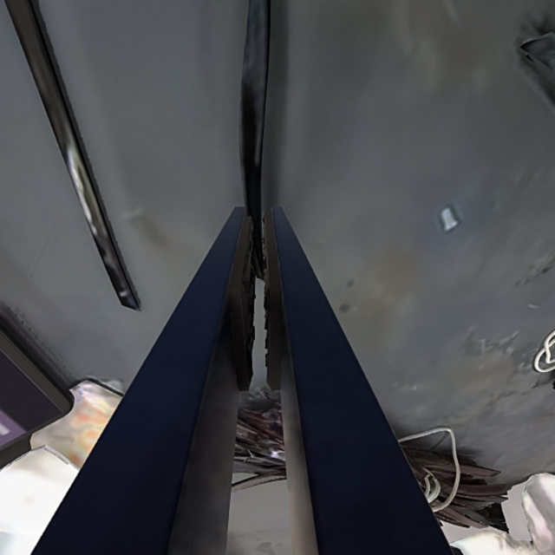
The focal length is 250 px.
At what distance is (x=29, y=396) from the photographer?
0.419 feet

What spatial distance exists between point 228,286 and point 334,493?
29 mm

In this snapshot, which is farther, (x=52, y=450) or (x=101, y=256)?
(x=52, y=450)

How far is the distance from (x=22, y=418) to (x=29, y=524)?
63mm

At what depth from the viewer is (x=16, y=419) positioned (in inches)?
5.03

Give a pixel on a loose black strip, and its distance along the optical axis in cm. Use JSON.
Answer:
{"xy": [58, 116], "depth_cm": 8.1}

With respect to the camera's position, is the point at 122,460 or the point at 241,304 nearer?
the point at 122,460

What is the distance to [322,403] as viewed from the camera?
0.070 ft

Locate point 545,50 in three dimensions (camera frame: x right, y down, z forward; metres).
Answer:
(0.087, -0.073, 0.080)

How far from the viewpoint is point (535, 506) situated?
23.9 cm

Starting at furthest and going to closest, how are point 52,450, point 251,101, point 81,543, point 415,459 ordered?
point 415,459, point 52,450, point 251,101, point 81,543

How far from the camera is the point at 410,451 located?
0.196 metres

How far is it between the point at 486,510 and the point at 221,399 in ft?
1.274

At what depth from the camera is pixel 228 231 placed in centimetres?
6.0

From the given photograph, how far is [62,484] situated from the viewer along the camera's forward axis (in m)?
0.136

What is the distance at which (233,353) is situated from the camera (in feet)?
0.144

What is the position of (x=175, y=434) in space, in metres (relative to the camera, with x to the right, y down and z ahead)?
(-0.008, 0.012, 0.019)
